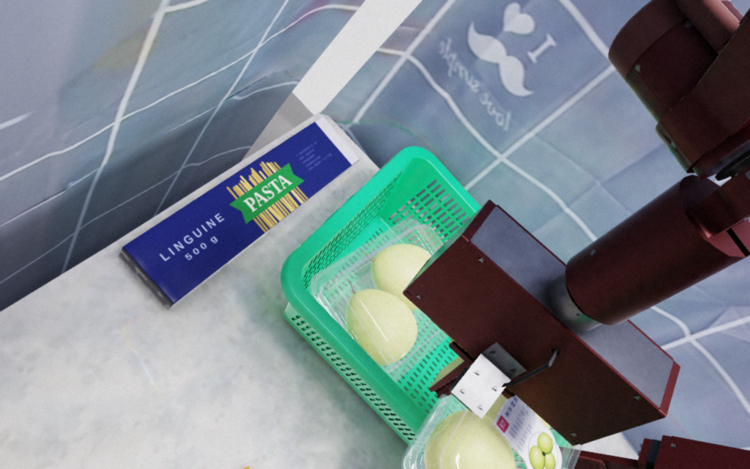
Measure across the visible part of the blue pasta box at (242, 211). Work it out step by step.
Real size ≈ 6.9 cm
Opposite edges: (220, 183), (262, 237)
Size in pixels = √((262 − 220)² + (237 − 183)²) = 68 px
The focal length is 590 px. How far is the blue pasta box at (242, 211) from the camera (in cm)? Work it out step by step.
Depth = focal length × real size ÷ size in pixels = 590 × 6.9 ÷ 68 = 59.9 cm
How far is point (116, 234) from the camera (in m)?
0.83
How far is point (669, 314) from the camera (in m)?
0.66
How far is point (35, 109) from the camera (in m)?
0.37
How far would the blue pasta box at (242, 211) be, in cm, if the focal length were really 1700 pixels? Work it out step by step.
Depth = focal length × real size ÷ size in pixels = 1700 × 6.9 ÷ 68 = 172.5 cm
